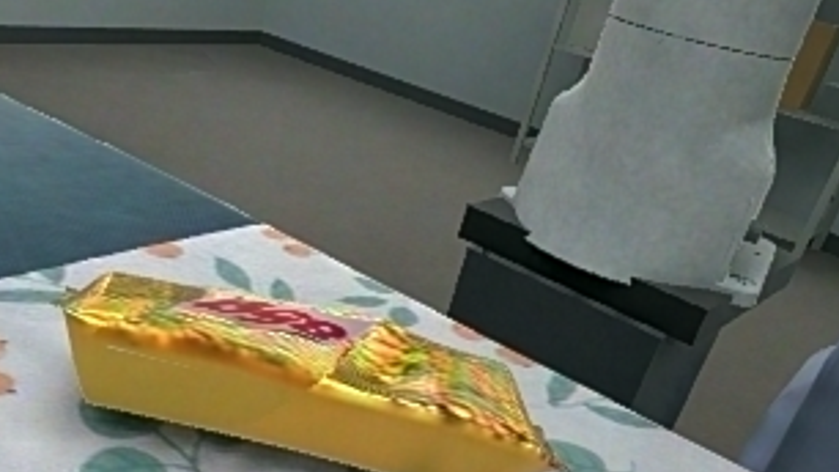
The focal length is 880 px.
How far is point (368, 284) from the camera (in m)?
0.51
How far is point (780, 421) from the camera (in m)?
0.62
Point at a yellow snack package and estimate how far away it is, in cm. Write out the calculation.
Pixel: (407, 393)
Opposite edges: (65, 319), (545, 435)
Span in the image = sqrt((545 - 65)^2 + (435 - 319)^2) = 494 px
Real span: about 16.9 cm
Distance = focal length * real span / span in the image = 880 * 16.9 / 494 = 30.1 cm
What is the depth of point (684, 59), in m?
0.50
